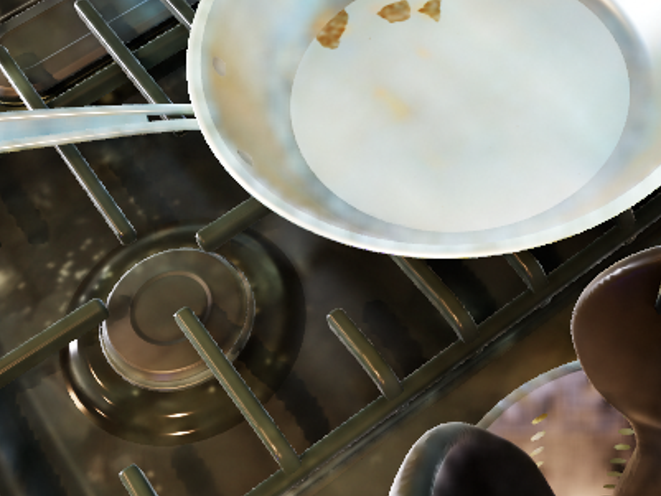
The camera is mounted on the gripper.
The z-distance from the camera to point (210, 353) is 0.472 meters.
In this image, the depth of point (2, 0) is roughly 0.688 meters.
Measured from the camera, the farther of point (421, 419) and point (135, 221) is point (135, 221).
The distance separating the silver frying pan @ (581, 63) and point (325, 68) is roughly 0.139 meters.
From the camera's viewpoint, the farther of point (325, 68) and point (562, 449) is point (325, 68).
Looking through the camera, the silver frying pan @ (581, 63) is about 0.524 meters away.
